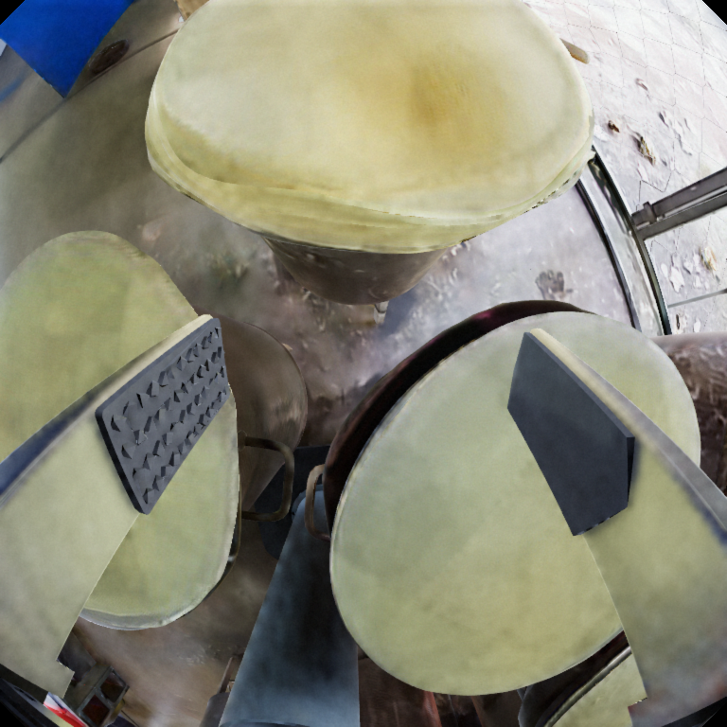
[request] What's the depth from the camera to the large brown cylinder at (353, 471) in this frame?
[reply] approximately 0.234 m
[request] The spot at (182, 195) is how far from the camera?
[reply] approximately 1.006 m
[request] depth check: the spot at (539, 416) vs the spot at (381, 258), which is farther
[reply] the spot at (381, 258)
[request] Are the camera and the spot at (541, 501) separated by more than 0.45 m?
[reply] nope
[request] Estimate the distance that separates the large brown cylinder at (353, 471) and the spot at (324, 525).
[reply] approximately 0.595 m
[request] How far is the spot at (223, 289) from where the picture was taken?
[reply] approximately 1.010 m
